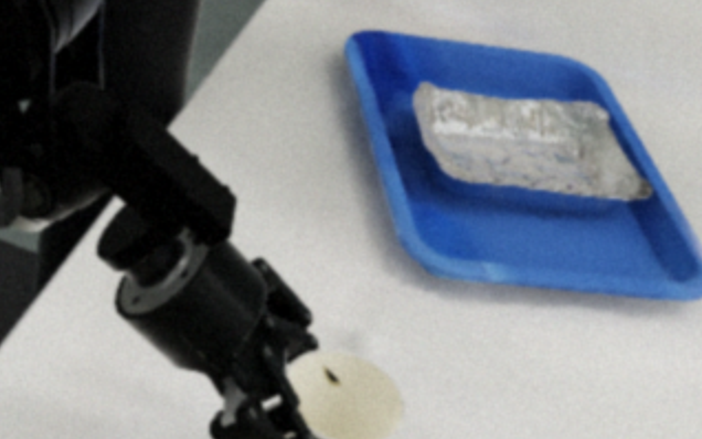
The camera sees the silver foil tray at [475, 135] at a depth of 123.8cm.
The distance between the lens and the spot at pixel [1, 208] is 62.9cm.
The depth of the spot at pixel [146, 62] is 111.1cm.
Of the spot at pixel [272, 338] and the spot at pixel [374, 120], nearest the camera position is the spot at pixel [272, 338].
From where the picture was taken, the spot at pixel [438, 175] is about 114.9cm away.
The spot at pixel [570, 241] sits 114.4cm from the camera.
